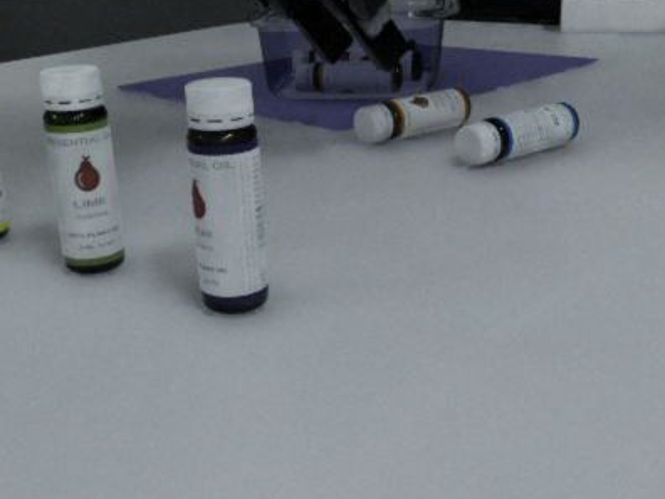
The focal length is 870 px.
The white cylinder near (x=79, y=220) lies at roughly 330 millimetres from the camera.
Measured from the camera, point (x=36, y=2) sits behind point (x=22, y=88) by 1211 millimetres.
Seen from the camera, point (x=519, y=74) lies at a depth of 709 millimetres.
